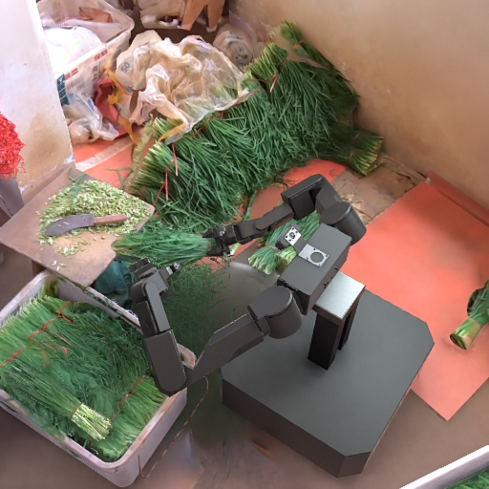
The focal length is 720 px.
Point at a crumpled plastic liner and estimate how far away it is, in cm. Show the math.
Location: (190, 64)
Endpoints: (134, 109), (224, 54)
Span in pixels = √((224 - 134)² + (109 - 54)²) = 105 px
Physical span ≈ 46.5 cm
Depth = focal length · physical span / span in pixels = 720 · 46.5 / 105 = 318.9 cm
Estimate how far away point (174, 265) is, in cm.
224.6
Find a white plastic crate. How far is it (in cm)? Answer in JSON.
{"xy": [168, 415], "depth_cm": 247.7}
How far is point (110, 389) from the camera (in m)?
2.358
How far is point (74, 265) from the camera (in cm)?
256.2
